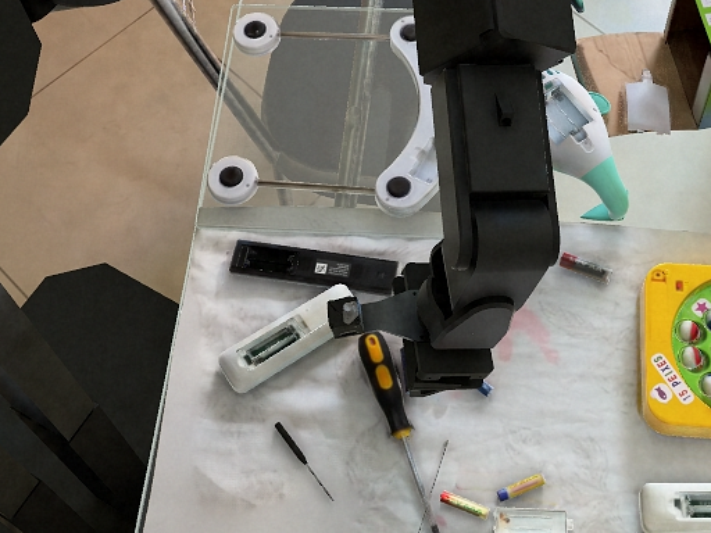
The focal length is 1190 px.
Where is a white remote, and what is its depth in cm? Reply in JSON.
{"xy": [295, 336], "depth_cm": 109.8}
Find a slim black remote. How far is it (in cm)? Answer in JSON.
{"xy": [336, 272], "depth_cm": 113.0}
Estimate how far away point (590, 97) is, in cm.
114.3
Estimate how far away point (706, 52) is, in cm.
125.9
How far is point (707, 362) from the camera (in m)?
1.06
